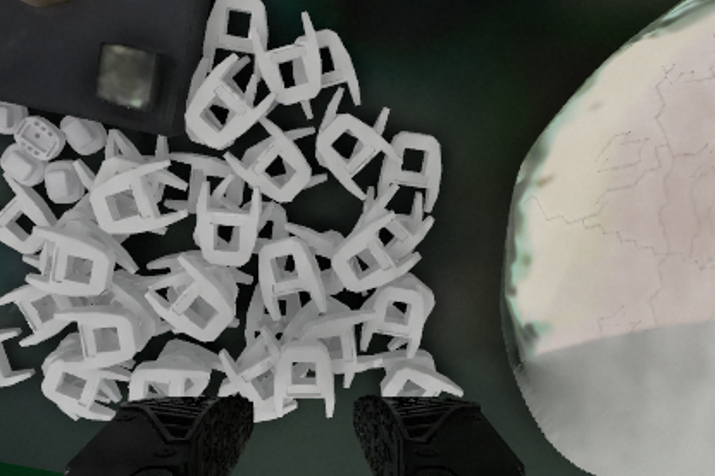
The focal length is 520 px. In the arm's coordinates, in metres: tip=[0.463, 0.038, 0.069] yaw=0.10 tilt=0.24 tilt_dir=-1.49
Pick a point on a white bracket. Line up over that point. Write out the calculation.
White bracket: at (326, 383)
Going straight down, the gripper lands at: (304, 386)
Gap right in the picture ≈ 0.007 m
Gap up in the picture ≈ 0.002 m
Picture right, in the arm's axes = (cos(yaw), sin(yaw)) = (cos(0.10), sin(0.10)) = (0.995, 0.100)
Picture up, in the arm's axes = (-sin(yaw), cos(yaw)) = (-0.100, 0.995)
Move = gap right * picture right + gap up * picture up = 0.007 * (0.995, 0.100) + 0.002 * (-0.100, 0.995) = (0.007, 0.003) m
Target = tip + move = (0.463, 0.038) + (0.007, 0.003) = (0.470, 0.041) m
Distance to move = sqrt(0.007^2 + 0.003^2) = 0.008 m
Lined up before the move (within 0.02 m)? 0.008 < 0.02, so yes
